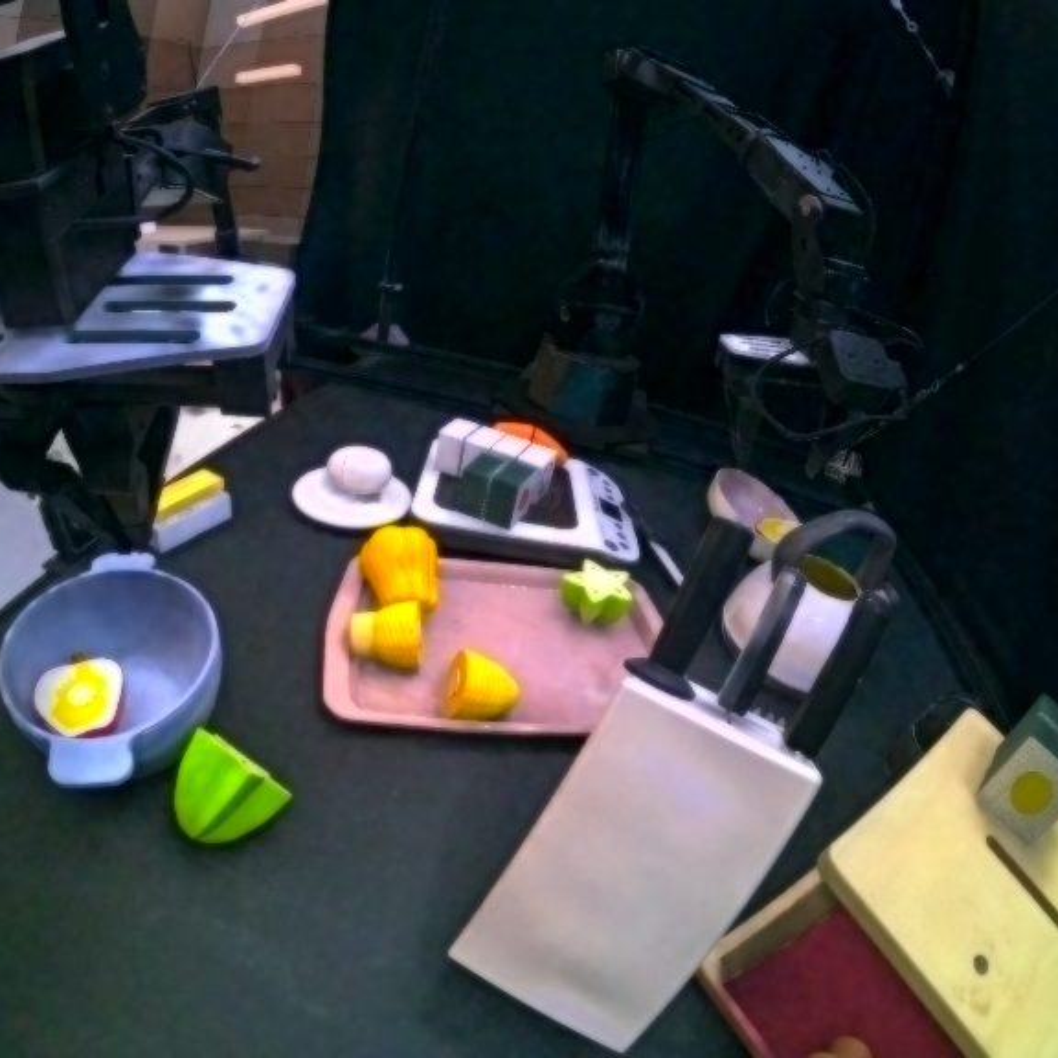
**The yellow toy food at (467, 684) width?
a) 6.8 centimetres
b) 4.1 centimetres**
b) 4.1 centimetres

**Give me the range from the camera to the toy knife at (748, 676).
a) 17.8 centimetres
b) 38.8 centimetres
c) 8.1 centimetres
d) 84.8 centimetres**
a) 17.8 centimetres

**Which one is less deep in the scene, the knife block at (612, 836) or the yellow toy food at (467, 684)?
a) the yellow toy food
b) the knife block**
b) the knife block

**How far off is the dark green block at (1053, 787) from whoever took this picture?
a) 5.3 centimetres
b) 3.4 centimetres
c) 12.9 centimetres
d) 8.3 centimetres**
c) 12.9 centimetres

